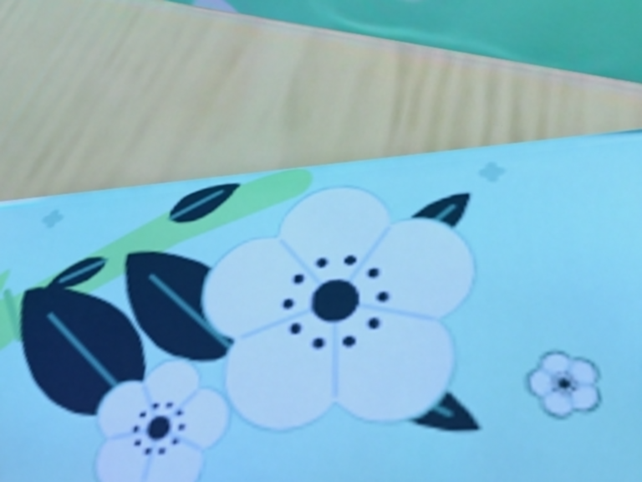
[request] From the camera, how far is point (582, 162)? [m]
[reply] About 0.117 m from the camera.
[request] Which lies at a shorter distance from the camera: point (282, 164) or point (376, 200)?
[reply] The closer one is point (376, 200).
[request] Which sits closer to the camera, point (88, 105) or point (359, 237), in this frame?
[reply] Pretty sure it's point (359, 237).
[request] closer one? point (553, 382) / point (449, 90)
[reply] The nearer one is point (553, 382).
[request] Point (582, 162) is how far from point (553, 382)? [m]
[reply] About 0.040 m.
